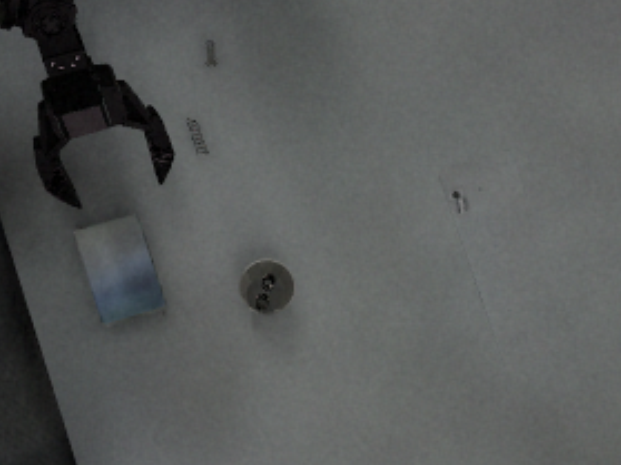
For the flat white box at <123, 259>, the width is 8 centimeters.
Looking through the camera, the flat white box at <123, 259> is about 98 centimeters away.
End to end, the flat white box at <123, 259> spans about 12 centimeters.
